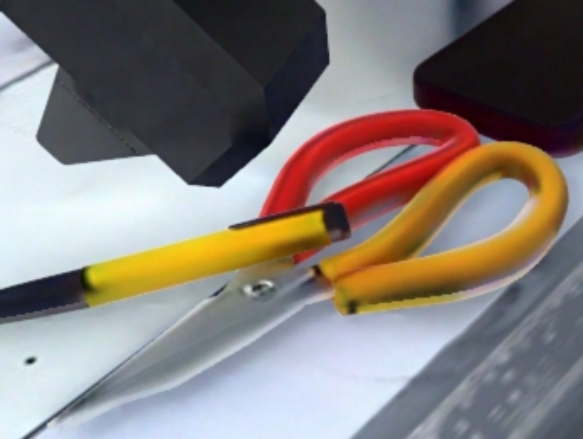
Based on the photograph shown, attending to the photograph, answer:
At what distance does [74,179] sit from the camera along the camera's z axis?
0.470 meters

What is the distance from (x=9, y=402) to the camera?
1.230 ft

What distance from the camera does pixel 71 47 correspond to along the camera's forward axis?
0.228 metres

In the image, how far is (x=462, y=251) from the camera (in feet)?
1.275

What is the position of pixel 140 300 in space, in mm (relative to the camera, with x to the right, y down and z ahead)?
(-52, 28, 408)

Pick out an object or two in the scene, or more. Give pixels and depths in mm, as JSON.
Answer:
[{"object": "black case", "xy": [550, 42], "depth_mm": 496}]

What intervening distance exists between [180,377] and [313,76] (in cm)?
14.5

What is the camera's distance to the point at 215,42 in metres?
0.220

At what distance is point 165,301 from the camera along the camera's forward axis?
1.332ft

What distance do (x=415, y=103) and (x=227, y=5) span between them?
269 millimetres

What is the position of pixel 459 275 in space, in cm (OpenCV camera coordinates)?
(5.5, 1.8, 38.4)

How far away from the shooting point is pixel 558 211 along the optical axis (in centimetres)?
40.8

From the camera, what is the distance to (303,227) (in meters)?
0.390

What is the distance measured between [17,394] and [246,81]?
19.2cm

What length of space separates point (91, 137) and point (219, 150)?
3.04 inches
